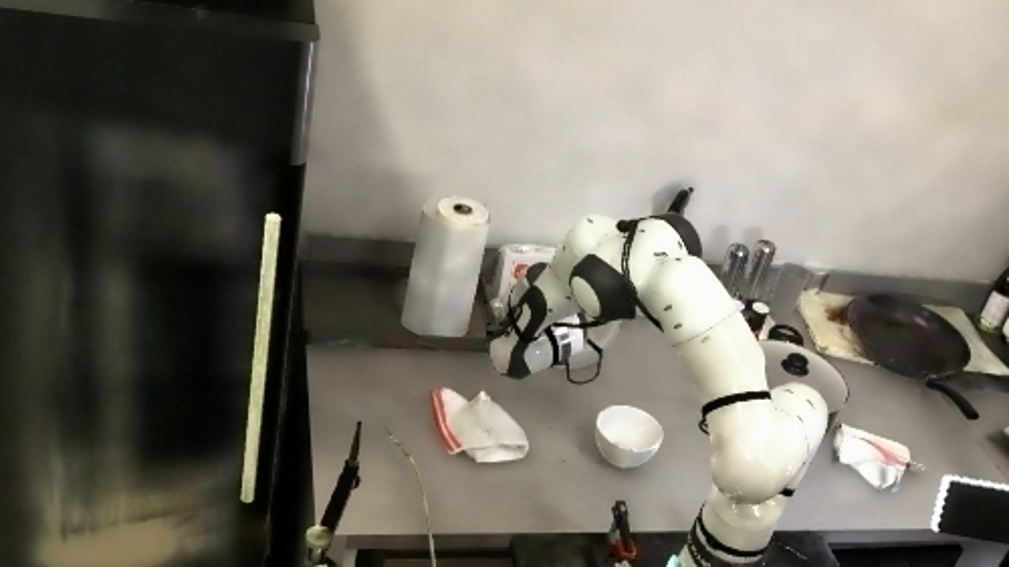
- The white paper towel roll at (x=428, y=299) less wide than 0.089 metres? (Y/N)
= N
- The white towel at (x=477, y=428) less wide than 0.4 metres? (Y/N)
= Y
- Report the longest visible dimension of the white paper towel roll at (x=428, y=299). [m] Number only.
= 0.29
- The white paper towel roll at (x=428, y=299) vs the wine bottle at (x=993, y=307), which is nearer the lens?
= white paper towel roll
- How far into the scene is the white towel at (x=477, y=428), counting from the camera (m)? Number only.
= 2.08
